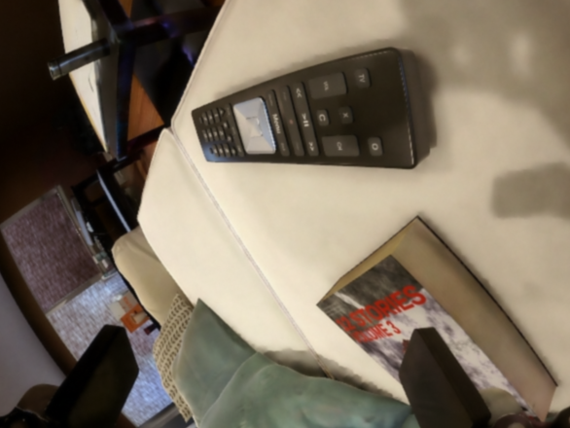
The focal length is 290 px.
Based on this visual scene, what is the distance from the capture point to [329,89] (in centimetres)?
11.1

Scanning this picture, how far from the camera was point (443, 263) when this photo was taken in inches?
5.17

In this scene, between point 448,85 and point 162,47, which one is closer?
point 448,85

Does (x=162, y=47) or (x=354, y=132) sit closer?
(x=354, y=132)

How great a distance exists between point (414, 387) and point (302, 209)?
156mm

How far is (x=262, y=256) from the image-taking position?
34.0 cm

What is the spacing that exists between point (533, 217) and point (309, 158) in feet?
0.362

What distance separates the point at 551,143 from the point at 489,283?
8.4 centimetres

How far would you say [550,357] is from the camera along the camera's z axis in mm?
110

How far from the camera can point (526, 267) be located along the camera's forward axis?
0.104 metres

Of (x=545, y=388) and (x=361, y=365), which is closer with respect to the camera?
(x=545, y=388)

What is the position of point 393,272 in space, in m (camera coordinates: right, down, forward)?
(0.053, 0.028, 0.131)

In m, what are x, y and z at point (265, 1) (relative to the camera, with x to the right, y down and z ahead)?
(-0.011, -0.130, 0.142)

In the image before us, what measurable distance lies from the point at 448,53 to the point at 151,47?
1255mm

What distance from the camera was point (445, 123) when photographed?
10.4 centimetres

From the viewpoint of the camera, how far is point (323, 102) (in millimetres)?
118

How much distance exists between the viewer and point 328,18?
116 mm
